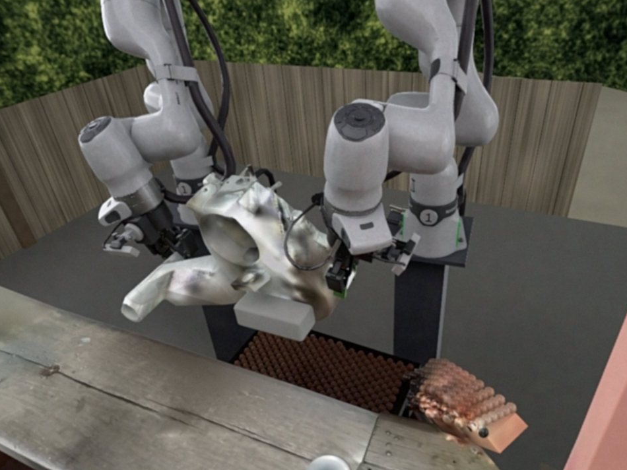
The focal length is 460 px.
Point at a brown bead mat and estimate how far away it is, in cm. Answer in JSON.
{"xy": [287, 358], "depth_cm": 132.0}
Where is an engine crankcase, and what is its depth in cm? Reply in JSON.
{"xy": [241, 237], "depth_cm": 92.1}
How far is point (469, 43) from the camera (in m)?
0.723
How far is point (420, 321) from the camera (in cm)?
136.1
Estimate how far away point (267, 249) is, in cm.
82.3
